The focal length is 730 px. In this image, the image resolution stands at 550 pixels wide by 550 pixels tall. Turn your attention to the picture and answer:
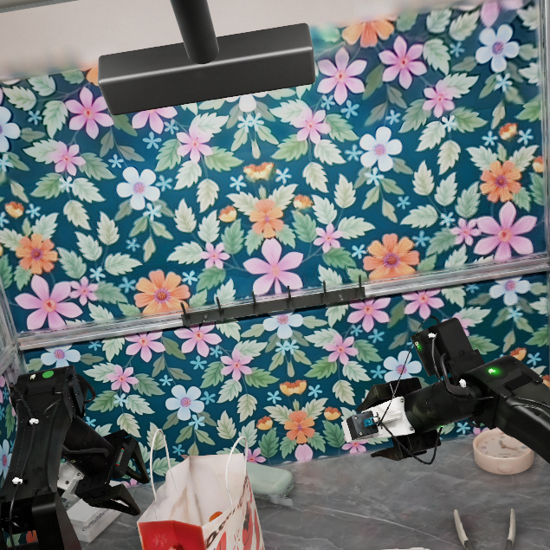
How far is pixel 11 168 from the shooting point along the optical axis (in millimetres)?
1498

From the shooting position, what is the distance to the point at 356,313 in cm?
162.0

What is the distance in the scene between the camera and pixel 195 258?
5.142ft

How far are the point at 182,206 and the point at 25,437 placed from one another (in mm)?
733

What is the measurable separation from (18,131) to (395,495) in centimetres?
106.6

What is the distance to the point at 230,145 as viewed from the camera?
4.887 feet

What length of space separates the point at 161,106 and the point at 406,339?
116.5cm

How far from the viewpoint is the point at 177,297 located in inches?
62.81

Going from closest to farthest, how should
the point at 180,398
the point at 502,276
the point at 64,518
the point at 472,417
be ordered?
1. the point at 64,518
2. the point at 472,417
3. the point at 502,276
4. the point at 180,398

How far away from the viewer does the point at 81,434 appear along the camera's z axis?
103.2 centimetres

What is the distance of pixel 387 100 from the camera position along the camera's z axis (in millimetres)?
1471

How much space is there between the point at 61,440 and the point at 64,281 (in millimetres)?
698

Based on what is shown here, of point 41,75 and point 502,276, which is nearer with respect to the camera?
point 41,75

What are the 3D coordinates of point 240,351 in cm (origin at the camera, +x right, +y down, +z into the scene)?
(-7.8, 17.2, 164.2)

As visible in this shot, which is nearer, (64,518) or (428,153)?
(64,518)

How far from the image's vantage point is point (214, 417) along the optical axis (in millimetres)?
1685

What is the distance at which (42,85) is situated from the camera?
1.446 m

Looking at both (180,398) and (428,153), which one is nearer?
(428,153)

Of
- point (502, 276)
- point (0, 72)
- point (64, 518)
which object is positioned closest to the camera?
point (64, 518)

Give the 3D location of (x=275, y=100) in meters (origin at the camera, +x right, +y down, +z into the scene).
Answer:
(0.002, -0.347, 1.463)

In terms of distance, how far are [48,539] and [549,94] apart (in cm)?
120.7

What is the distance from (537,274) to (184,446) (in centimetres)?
89.0

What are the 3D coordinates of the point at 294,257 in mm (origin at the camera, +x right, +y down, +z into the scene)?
(43, -37, 1574)
